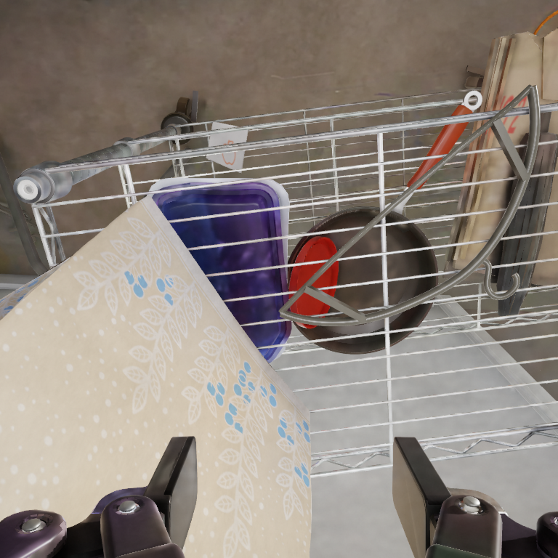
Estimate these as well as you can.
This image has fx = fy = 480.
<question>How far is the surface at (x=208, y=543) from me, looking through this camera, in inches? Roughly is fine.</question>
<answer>13</answer>
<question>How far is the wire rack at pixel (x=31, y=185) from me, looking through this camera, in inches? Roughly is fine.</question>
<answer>17</answer>
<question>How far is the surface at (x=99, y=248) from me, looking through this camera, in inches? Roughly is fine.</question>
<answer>14</answer>
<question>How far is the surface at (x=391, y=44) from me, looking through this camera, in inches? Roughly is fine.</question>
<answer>52</answer>
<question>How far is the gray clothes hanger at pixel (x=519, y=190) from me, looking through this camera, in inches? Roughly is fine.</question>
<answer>18</answer>
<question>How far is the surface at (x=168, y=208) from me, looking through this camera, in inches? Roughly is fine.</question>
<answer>25</answer>
